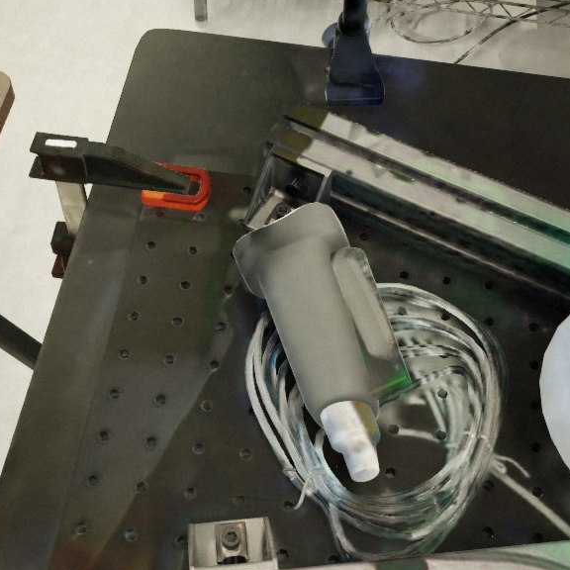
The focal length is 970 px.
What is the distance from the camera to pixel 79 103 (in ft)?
5.657

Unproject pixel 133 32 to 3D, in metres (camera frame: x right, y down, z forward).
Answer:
(-0.285, -0.474, 1.831)

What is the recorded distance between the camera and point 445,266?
576mm

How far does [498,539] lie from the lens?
0.483 metres

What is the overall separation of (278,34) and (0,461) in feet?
3.124

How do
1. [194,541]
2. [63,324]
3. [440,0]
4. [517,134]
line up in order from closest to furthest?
[194,541] → [63,324] → [517,134] → [440,0]

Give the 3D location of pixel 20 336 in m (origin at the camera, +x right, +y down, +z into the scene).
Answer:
(-0.317, 0.062, 1.163)

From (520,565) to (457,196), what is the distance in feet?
0.731

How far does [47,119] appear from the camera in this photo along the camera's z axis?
1701 millimetres

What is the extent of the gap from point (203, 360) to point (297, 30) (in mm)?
1413

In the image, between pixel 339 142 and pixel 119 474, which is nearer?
pixel 119 474

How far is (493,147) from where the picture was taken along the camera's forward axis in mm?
648

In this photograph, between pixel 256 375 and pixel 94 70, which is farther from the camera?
pixel 94 70

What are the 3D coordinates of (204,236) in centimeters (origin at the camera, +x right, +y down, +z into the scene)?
(-4.8, -2.9, 58.3)

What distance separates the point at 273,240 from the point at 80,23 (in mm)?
1444

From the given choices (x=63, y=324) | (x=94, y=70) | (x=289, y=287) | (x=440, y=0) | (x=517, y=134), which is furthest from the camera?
(x=440, y=0)

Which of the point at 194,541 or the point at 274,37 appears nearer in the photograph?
the point at 194,541

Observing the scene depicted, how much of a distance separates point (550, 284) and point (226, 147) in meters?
0.227

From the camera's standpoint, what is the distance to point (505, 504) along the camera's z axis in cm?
49.4

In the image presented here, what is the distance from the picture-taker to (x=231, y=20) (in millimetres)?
1857

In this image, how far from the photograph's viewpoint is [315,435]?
51.1 centimetres

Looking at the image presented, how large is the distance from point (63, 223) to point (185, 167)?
0.366ft

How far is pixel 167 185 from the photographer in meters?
0.588
